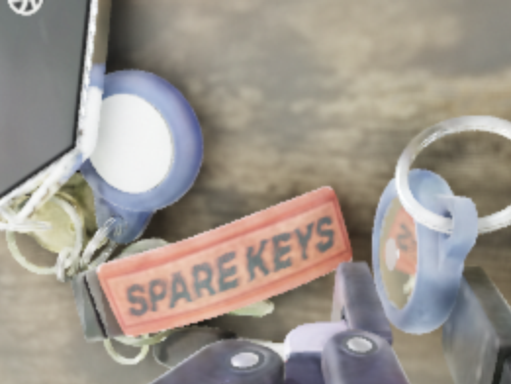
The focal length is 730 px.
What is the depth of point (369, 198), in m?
0.187
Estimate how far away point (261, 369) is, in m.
0.110
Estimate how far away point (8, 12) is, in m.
0.183
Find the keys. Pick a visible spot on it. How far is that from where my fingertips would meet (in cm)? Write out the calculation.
Where the fingertips would meet: at (407, 303), depth ≈ 16.4 cm
Keys: at (46, 138), depth ≈ 18.8 cm
Forward = object depth - fingertip depth = 18.8 - 16.4 = 2.4 cm
Right of the fingertips ≈ -8.8 cm
Down from the fingertips ≈ -4.2 cm
Total distance = √(forward² + right² + down²) = √(2.4² + (-8.8)² + (-4.2)²) = 10.0 cm
